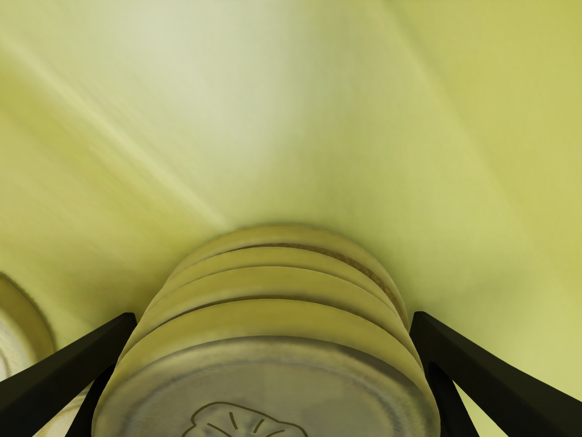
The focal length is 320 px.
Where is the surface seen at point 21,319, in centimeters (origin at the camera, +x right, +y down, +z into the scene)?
(-7.9, 3.0, 9.4)

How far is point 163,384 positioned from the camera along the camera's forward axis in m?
0.062

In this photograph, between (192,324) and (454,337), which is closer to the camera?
(192,324)

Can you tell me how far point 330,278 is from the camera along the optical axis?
71mm

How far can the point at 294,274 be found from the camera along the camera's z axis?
0.069 m

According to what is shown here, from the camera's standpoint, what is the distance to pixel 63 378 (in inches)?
2.76

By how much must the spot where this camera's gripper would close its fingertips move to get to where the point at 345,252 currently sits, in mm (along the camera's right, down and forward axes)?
(19, -27, -22)

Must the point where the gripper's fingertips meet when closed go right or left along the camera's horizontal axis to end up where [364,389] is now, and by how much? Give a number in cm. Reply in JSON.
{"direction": "right", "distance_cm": 2.0}

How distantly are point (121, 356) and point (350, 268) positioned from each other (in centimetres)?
5.7

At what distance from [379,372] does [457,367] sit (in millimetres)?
31

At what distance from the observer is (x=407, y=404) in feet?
0.218

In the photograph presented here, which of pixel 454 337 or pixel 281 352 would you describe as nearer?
pixel 281 352

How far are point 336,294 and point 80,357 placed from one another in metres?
0.062

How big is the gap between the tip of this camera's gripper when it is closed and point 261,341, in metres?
0.050

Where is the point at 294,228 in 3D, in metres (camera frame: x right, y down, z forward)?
(0.001, 0.003, 0.086)

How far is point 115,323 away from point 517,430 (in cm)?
9.9

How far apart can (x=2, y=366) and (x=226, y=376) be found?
8.6cm

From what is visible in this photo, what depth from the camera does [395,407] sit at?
0.067 metres

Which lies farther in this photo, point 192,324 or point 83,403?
point 83,403

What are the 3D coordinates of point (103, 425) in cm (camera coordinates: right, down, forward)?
(-3.9, 4.3, 6.7)

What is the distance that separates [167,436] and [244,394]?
22mm

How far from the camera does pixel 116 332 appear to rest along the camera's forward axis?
9.0cm

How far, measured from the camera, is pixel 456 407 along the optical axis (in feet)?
0.288

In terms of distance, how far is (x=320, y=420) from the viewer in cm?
6.9
